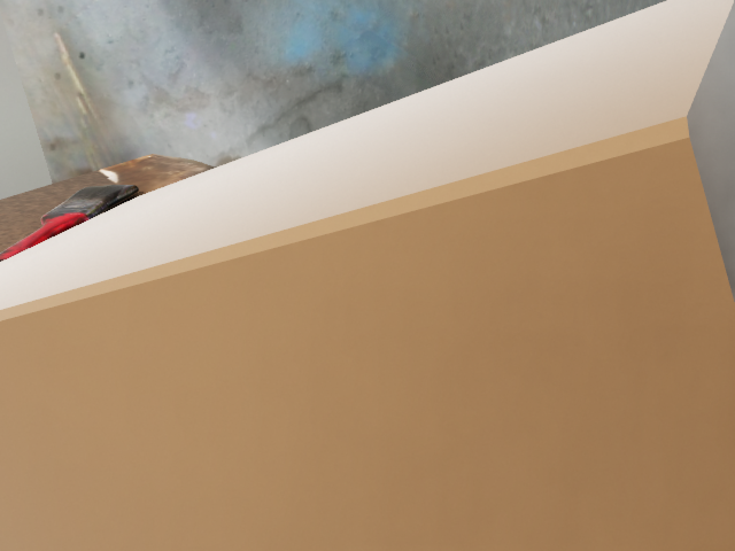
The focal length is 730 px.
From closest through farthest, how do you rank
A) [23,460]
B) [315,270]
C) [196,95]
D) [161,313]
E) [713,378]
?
[713,378] < [315,270] < [161,313] < [23,460] < [196,95]

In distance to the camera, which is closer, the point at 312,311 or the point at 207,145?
the point at 312,311

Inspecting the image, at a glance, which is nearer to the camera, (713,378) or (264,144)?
(713,378)

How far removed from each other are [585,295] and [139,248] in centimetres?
11.1

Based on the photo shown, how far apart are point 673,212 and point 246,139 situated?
1.063m

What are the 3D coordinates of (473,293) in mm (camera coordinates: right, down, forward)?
(15, 3, 104)

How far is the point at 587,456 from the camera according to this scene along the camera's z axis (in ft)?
0.350

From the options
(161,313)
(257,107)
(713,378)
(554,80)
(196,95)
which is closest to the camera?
(713,378)

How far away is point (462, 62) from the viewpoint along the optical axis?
4.676ft

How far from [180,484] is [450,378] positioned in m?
0.076

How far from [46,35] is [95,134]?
0.423ft

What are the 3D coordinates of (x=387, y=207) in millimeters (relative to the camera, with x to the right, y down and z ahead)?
(3, -10, 106)

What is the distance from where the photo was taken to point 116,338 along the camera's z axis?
146mm

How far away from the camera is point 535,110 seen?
13.1 centimetres

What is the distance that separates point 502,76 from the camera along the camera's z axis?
0.728ft

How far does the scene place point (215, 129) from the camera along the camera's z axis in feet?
3.486

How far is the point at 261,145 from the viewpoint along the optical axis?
112.9cm

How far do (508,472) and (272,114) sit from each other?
1.065 m

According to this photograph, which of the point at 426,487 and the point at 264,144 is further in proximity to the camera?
the point at 264,144

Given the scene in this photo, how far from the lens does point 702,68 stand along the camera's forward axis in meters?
0.107

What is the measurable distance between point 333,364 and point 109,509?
88mm

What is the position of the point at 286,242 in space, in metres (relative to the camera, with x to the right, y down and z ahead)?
(-0.013, -0.005, 0.116)

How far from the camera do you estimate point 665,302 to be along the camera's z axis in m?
0.092
